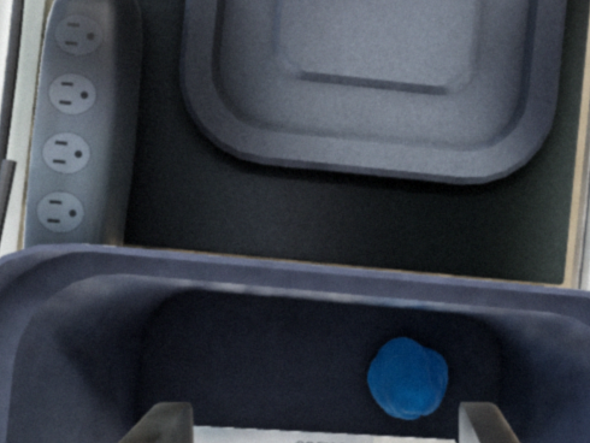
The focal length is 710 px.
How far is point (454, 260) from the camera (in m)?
0.557
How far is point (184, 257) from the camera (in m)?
0.329
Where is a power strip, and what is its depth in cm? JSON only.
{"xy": [101, 134], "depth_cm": 47.7}
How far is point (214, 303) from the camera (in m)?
0.559
